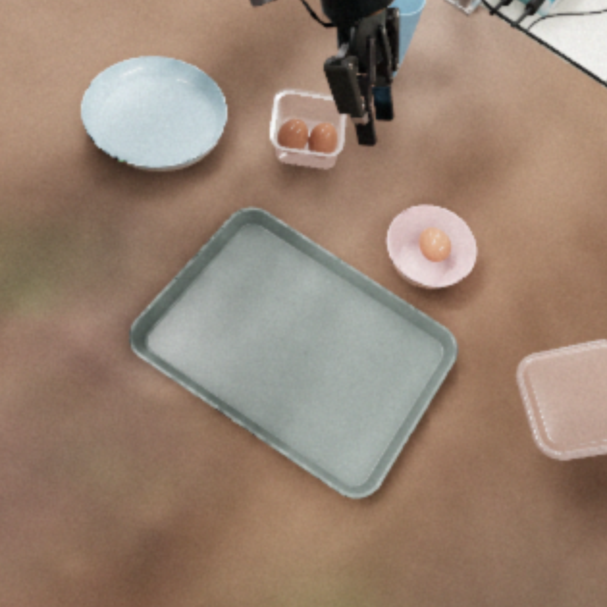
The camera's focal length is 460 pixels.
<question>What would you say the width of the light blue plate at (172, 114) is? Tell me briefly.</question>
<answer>About 181 mm across.</answer>
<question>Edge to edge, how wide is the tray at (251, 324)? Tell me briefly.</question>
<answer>I'd say 349 mm.</answer>
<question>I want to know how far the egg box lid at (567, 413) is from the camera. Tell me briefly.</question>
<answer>Depth: 400 mm.</answer>
